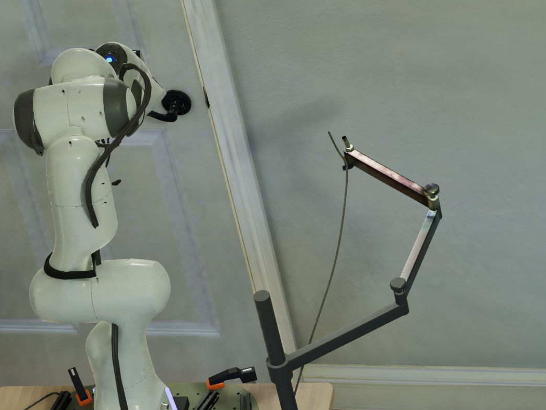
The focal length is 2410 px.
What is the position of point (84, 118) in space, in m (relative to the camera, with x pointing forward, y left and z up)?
(4.235, 0.330, 0.151)

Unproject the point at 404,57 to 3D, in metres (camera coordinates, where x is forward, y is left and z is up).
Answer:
(4.914, -0.268, 0.300)

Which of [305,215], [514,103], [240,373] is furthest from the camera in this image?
[305,215]

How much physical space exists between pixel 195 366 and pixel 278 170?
67.7cm

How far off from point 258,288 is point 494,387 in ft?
1.912

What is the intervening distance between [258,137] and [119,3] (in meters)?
0.425

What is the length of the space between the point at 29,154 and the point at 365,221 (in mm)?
756

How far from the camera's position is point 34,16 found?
506.3 centimetres

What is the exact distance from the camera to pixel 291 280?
5397 millimetres

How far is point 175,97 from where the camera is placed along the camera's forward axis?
510.6 centimetres

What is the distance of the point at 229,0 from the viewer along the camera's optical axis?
491.4 centimetres

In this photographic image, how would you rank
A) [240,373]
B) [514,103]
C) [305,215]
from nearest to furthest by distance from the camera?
[240,373], [514,103], [305,215]

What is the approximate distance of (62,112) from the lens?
423.7cm

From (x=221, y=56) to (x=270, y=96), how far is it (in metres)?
0.145

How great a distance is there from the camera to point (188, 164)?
523.3cm

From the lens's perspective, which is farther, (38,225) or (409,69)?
(38,225)

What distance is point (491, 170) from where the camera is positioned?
5061mm

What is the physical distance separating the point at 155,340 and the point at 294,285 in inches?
16.22

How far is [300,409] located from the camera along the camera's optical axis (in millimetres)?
4555

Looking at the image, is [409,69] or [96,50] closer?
[96,50]

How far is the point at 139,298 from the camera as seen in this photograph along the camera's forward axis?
4281mm

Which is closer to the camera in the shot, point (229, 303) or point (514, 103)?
point (514, 103)

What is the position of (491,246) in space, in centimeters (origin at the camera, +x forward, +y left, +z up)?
(520.2, -47.2, -9.0)
